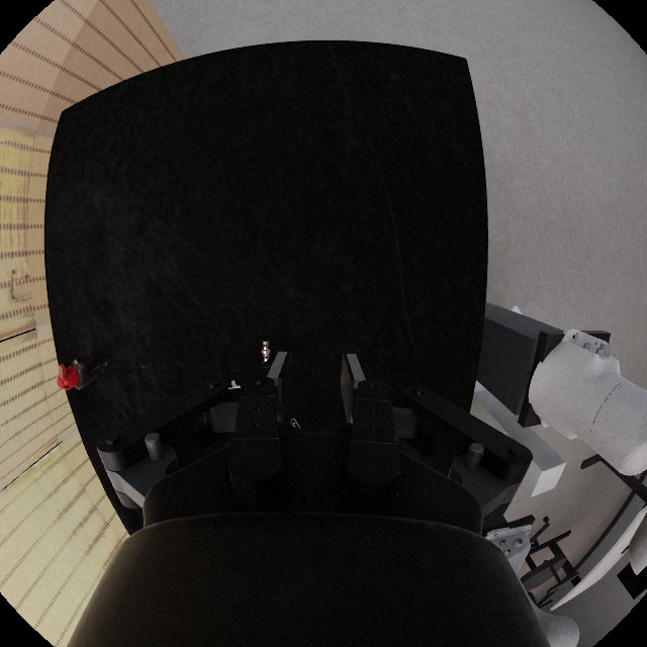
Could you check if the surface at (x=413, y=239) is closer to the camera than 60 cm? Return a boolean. True
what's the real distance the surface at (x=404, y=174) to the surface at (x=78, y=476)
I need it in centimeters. 122.0 cm.
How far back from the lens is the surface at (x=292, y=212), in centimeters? 33.5 cm.
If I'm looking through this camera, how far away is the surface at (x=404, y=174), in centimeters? 32.4 cm.
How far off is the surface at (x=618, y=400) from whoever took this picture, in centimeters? 22.1 cm.
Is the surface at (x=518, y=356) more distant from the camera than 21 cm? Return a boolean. True
